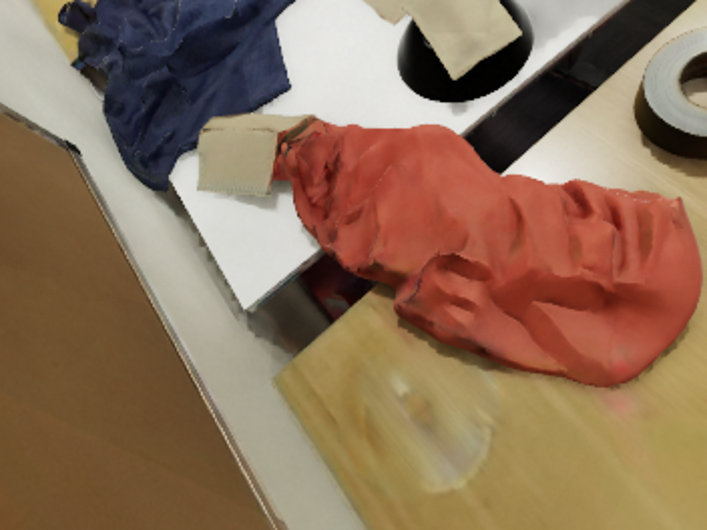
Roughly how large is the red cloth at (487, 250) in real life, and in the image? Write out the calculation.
True size: about 49.8 cm
Edges: (291, 190), (694, 313)
Size in pixels = sqrt((694 - 291)^2 + (313 - 190)^2) = 421 px
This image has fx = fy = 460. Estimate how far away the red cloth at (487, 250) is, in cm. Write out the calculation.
Distance = focal length * true size / size in pixels = 460 * 49.8 / 421 = 54.4 cm
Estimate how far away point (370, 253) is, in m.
0.599
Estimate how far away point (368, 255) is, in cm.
60.1
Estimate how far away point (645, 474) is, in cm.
45.7
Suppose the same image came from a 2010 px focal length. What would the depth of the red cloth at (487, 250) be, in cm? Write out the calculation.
Distance = focal length * true size / size in pixels = 2010 * 49.8 / 421 = 237.8 cm
